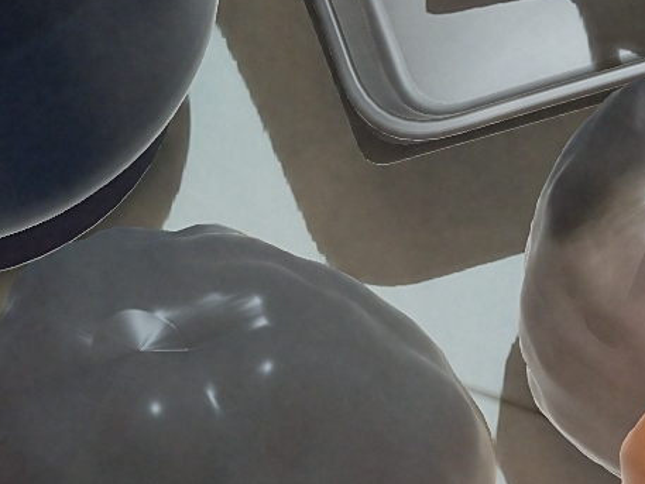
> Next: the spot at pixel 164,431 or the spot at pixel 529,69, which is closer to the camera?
Of the spot at pixel 164,431 and the spot at pixel 529,69, the one in front from the camera's view is the spot at pixel 164,431.
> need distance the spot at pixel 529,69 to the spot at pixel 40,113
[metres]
The estimated distance from the spot at pixel 40,113 to the spot at pixel 529,69 is 0.27 meters.
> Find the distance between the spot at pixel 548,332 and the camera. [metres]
In this image, the depth of the spot at pixel 548,332 is roughly 1.80 meters.
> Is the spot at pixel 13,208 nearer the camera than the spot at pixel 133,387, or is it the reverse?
Of the spot at pixel 13,208 and the spot at pixel 133,387, the lower depth value goes to the spot at pixel 133,387.
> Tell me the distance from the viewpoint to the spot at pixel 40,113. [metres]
The spot at pixel 40,113 sits 1.81 meters from the camera.
